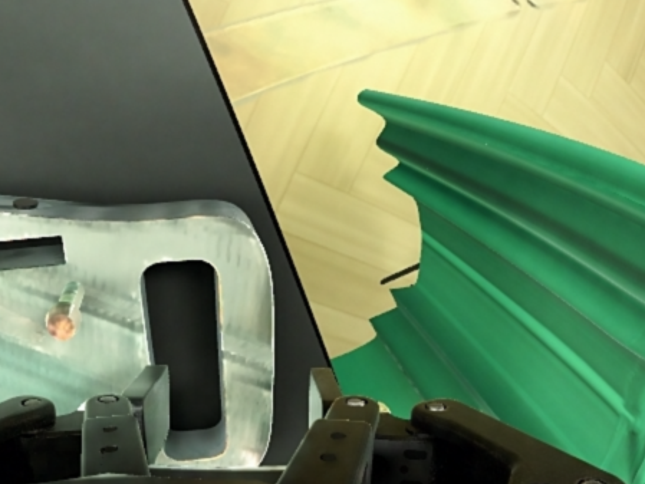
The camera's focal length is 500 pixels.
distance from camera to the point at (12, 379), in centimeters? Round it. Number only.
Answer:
16
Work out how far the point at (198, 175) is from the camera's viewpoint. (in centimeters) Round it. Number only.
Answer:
18
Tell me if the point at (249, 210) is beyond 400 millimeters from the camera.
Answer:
Nope
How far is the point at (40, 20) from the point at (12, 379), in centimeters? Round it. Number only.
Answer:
14
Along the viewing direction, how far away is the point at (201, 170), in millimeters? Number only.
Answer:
177
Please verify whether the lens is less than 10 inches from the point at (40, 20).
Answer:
Yep
